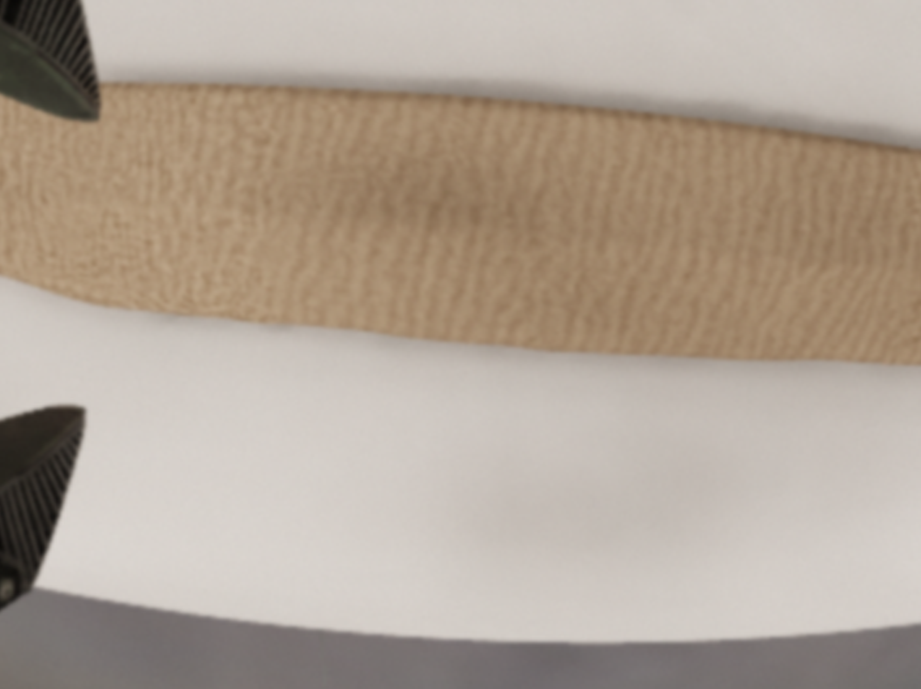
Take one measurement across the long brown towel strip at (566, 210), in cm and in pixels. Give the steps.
Actual span ~ 8.9 cm
Edges: (553, 352), (576, 104)
Span in the image = sqrt((576 - 553)**2 + (352 - 104)**2) = 249 px
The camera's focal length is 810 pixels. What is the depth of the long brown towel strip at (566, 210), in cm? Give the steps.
Distance from the camera = focal length * actual span / span in the image = 810 * 8.9 / 249 = 29.0 cm
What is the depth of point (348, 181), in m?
0.276
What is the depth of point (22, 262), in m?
0.301
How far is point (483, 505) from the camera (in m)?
0.333
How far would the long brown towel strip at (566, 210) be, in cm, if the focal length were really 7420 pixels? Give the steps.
Distance from the camera = focal length * actual span / span in the image = 7420 * 8.9 / 249 = 265.2 cm
